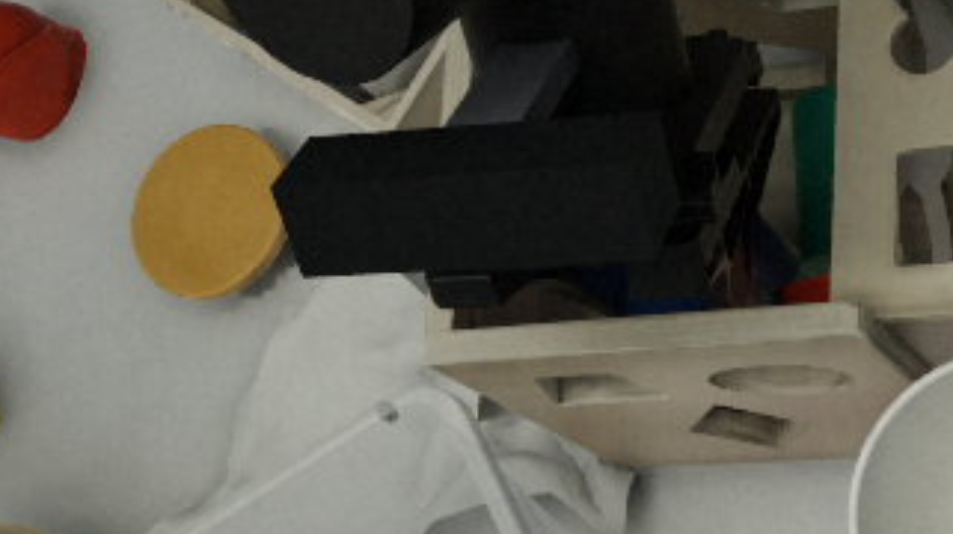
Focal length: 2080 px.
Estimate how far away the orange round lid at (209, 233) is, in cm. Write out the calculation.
Physical size ≈ 7.3 cm
Endpoints: (209, 124), (209, 299)
Size in pixels = 299 - 124 = 175 px
Distance = focal length × physical size / size in pixels = 2080 × 7.3 / 175 = 86.8 cm
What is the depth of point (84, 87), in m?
0.88
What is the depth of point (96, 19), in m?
0.89
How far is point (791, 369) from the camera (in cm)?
64.2
